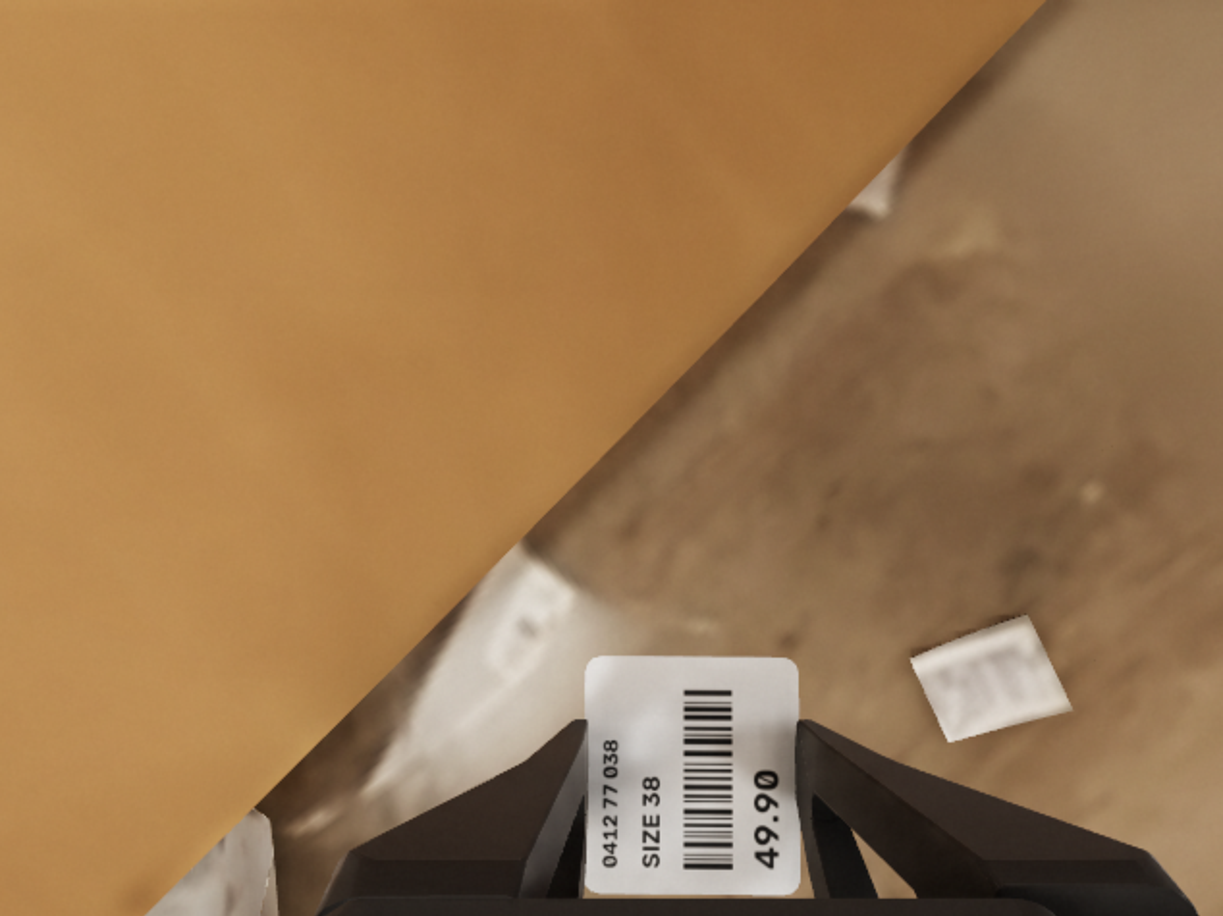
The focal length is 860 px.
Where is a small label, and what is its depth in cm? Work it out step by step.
Pixel: (977, 675)
Edges: (932, 707), (1049, 661)
Size in pixels = sqrt((1049 - 932)**2 + (707 - 661)**2) = 126 px
Real size ~ 4.0 cm
Depth = focal length * real size / size in pixels = 860 * 4.0 / 126 = 27.3 cm
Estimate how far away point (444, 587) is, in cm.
15.7
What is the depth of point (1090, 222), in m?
0.285
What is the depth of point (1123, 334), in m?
0.282
